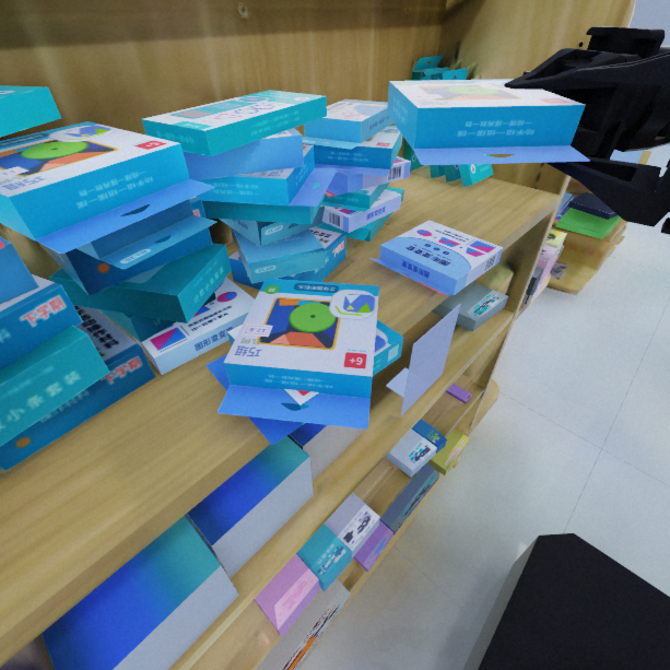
The pale lavender-blue panel at pixel (423, 375) sits 618 millimeters from the camera.
The camera sees pixel (253, 148) at a depth of 342 millimeters.
The depth of the slim teal box at pixel (213, 130) is 294 millimeters.
In this image, the depth of the teal puzzle box at pixel (430, 118) is roughly 250 millimeters.
The range from the camera to pixel (629, 131) is 333 millimeters.
distance from the pale lavender-blue panel at pixel (423, 375) to the slim teal box at pixel (213, 130) is roughly 466 millimeters
